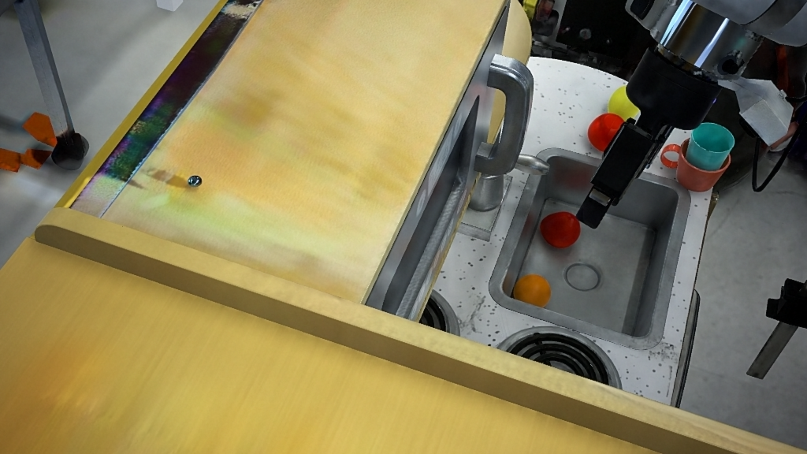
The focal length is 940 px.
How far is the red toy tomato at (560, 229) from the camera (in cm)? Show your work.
Physical size ≈ 4.4 cm
Edge pixels: (553, 213), (569, 246)
Size in the image = √((569 - 553)² + (246 - 213)²) = 37 px
Distance from the camera = focal length · physical size / size in the image = 940 · 4.4 / 37 = 111.8 cm
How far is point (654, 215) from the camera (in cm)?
114.6
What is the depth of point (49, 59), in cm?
162.0
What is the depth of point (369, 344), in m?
0.424
